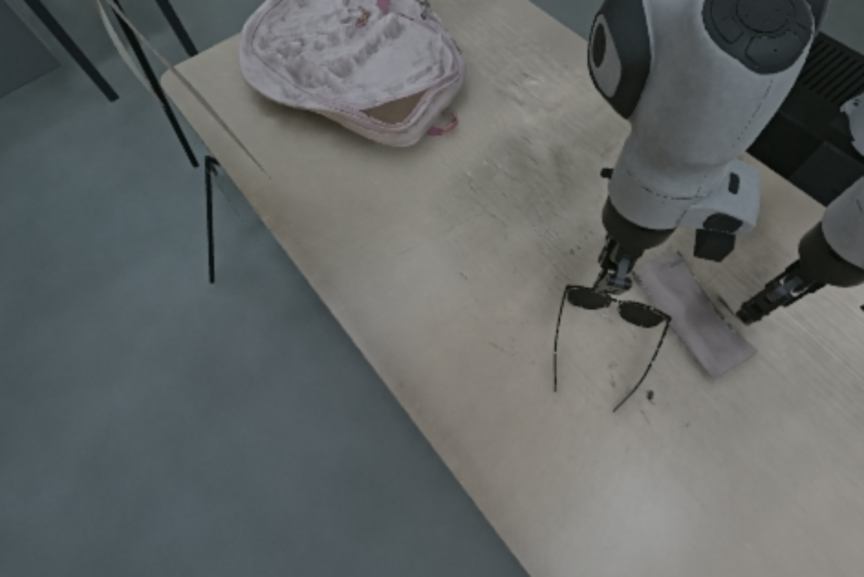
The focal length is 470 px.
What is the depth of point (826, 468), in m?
0.600
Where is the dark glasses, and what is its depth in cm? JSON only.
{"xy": [630, 308], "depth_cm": 66.1}
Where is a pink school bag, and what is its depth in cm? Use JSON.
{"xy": [383, 44], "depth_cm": 86.6}
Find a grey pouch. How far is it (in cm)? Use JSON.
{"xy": [725, 345], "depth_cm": 65.4}
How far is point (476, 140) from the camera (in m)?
0.832
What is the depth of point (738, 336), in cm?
66.4
